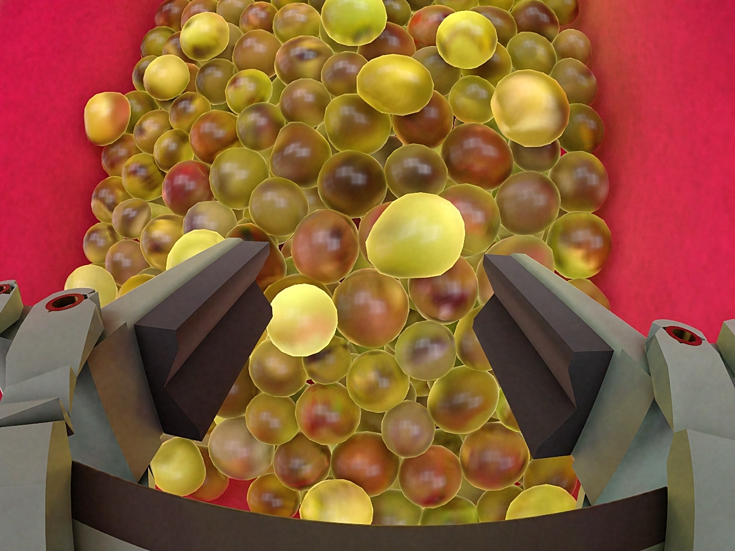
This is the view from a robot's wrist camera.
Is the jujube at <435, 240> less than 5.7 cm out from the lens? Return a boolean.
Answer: false
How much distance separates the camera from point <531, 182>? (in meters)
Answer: 0.163 m
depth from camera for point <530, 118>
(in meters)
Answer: 0.138 m
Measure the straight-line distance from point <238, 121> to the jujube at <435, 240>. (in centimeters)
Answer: 13.4 cm
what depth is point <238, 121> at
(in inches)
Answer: 7.4 in
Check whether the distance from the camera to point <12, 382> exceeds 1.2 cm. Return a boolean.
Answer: true
